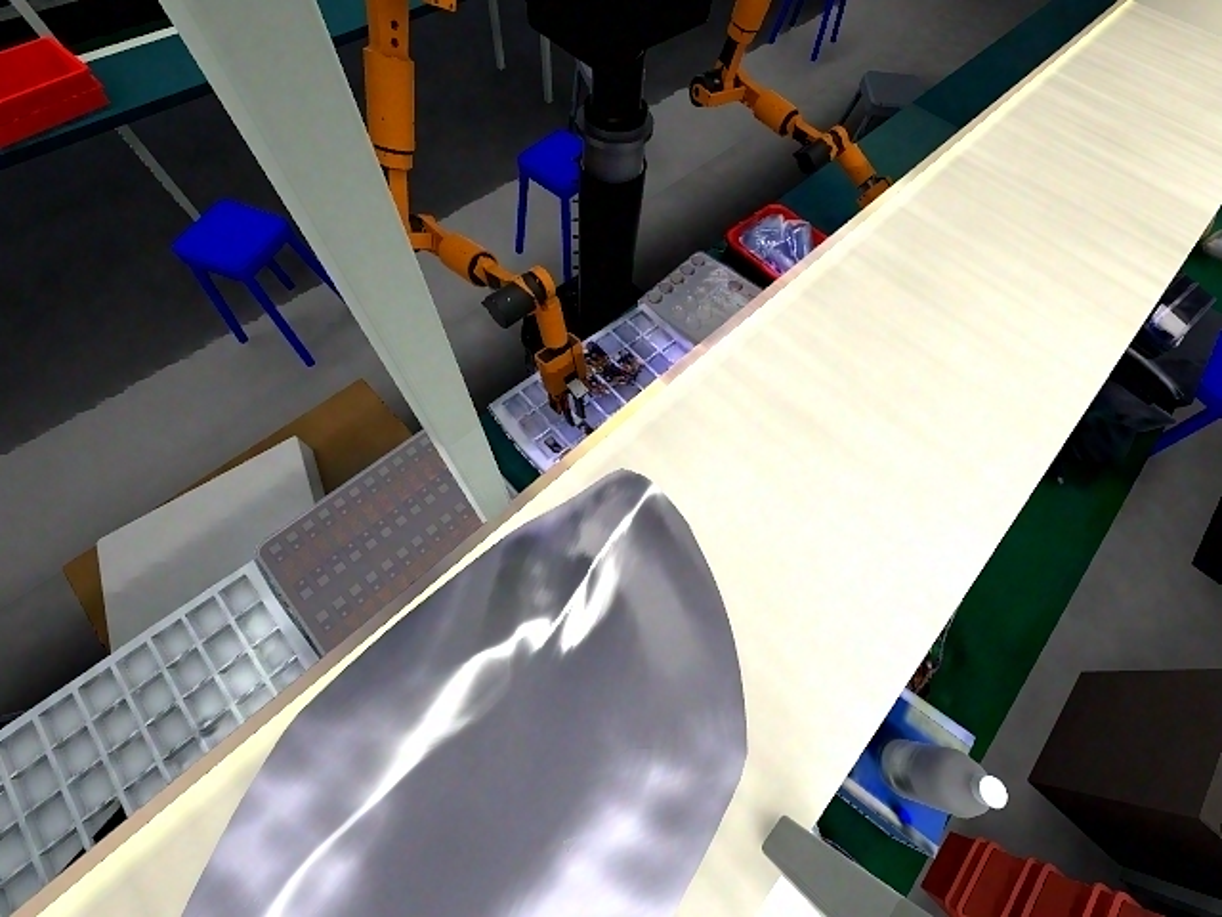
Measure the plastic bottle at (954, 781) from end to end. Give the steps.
Physical span: about 16.5 cm
Opposite edges: (880, 755), (1006, 800)
Span in the image = sqrt((1006 - 880)^2 + (800 - 755)^2) = 134 px
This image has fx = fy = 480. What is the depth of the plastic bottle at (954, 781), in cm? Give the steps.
Depth = focal length * physical span / span in the image = 480 * 16.5 / 134 = 59.1 cm
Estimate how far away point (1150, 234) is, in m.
0.793
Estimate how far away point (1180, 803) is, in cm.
111.1
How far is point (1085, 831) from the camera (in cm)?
141.6
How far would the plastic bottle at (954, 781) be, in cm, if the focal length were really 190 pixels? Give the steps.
Depth = focal length * physical span / span in the image = 190 * 16.5 / 134 = 23.4 cm
